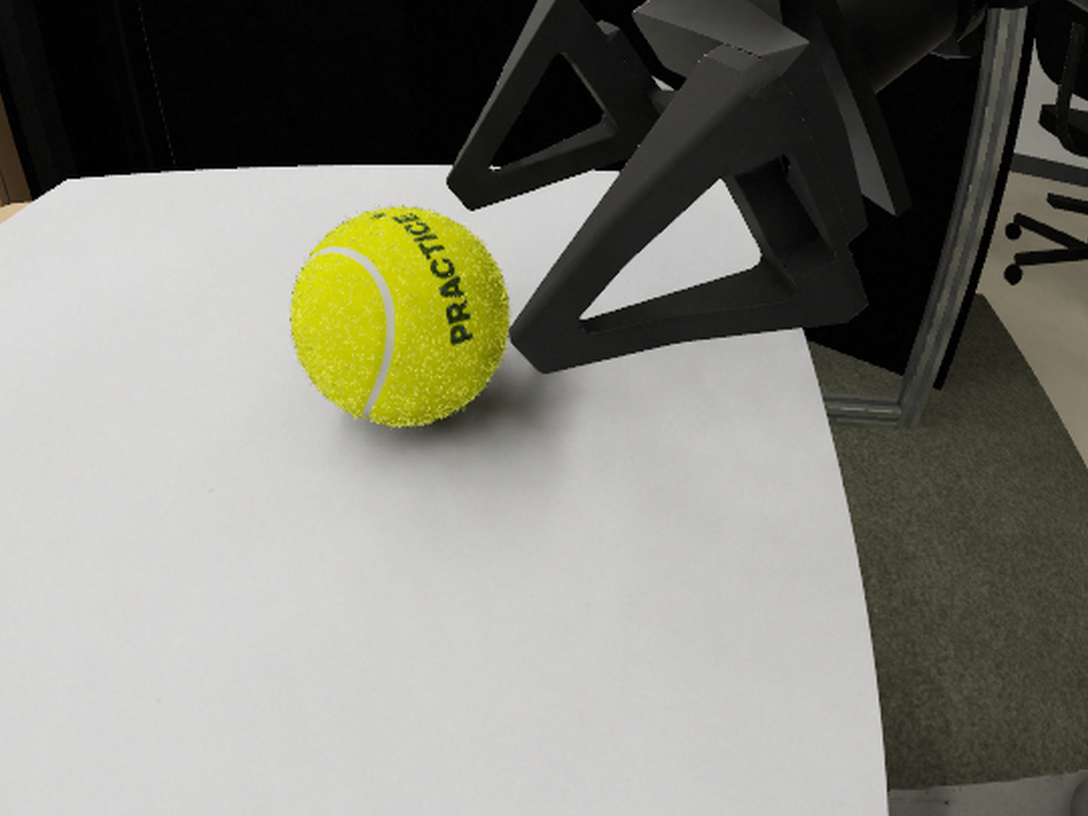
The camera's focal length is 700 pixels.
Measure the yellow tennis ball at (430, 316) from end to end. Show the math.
Actual span ≈ 6.3 cm
Opposite edges: (289, 316), (510, 316)
Span in pixels = 510 − 289 = 221 px
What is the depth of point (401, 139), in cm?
125.0
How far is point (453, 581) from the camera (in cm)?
16.9
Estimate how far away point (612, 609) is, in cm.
15.7
